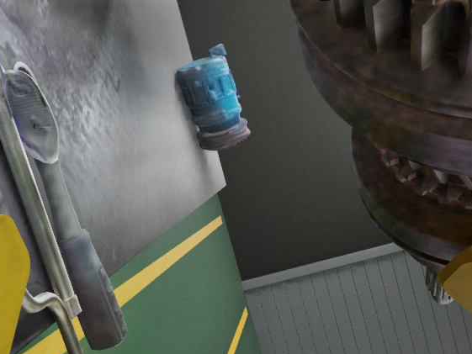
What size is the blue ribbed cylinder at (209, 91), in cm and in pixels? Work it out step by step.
Physical span ≈ 21.4 cm
Edges: (199, 59), (228, 148)
Span in pixels = √((228 - 199)² + (148 - 59)²) = 94 px
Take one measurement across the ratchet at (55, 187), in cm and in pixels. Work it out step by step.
Physical span ≈ 24.6 cm
Edges: (14, 69), (111, 347)
Span in pixels = √((111 - 14)² + (347 - 69)²) = 294 px
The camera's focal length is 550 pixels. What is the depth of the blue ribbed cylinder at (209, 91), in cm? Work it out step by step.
Depth = focal length · physical span / span in pixels = 550 · 21.4 / 94 = 125.2 cm
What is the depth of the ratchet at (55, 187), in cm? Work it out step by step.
Depth = focal length · physical span / span in pixels = 550 · 24.6 / 294 = 46.0 cm
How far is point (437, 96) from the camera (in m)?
0.086
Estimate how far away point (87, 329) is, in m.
0.475
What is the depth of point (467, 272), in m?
0.132
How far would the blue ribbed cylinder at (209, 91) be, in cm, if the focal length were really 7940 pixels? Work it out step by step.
Depth = focal length · physical span / span in pixels = 7940 · 21.4 / 94 = 1807.6 cm
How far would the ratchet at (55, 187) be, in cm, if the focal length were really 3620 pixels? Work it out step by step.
Depth = focal length · physical span / span in pixels = 3620 · 24.6 / 294 = 302.9 cm
